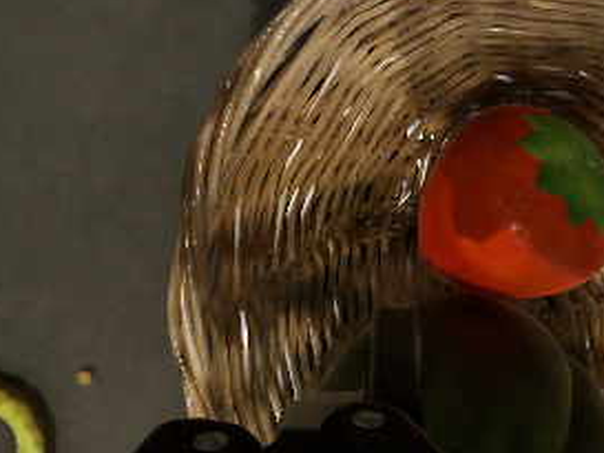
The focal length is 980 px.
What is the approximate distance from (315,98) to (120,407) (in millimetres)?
132

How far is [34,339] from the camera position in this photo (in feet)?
0.98

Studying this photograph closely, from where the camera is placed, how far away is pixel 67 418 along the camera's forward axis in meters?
0.30

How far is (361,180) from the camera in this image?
248 millimetres

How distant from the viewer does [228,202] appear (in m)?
0.22

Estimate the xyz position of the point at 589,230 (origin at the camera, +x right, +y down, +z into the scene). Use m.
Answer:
(0.062, 0.001, 0.208)

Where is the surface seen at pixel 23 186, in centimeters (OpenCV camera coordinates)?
(-7.8, -1.1, 28.4)

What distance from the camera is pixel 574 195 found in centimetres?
20.6

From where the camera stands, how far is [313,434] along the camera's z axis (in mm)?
126

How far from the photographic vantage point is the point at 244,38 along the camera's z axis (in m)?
0.26

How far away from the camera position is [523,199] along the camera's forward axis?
20.4 cm

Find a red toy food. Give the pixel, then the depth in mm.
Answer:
(525,215), 204 mm
